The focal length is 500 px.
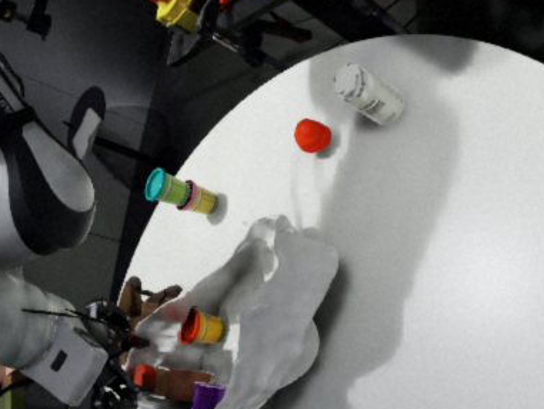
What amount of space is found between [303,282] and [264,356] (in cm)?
8.5

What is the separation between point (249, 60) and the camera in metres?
0.79

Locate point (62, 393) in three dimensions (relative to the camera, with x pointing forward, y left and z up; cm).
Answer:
(41.1, 19.0, -17.8)

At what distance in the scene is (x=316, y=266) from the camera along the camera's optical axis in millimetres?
520

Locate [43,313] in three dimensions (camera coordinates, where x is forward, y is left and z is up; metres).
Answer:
(0.423, 0.210, -0.104)

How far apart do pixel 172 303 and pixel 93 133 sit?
1.58 m

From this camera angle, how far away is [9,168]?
14.71 inches

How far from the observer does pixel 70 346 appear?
424 mm

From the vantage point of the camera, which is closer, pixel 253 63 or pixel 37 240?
pixel 37 240

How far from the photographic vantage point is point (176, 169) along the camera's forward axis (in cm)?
242.0

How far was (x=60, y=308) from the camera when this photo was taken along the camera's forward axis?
45.2cm

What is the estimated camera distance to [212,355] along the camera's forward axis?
68.3 cm

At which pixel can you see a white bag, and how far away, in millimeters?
(259, 306), 491 millimeters

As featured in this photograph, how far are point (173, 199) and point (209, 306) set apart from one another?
171 mm

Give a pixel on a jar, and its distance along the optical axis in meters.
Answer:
[173,379], 0.637 meters

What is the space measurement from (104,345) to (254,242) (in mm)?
231

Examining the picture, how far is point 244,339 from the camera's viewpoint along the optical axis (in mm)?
498
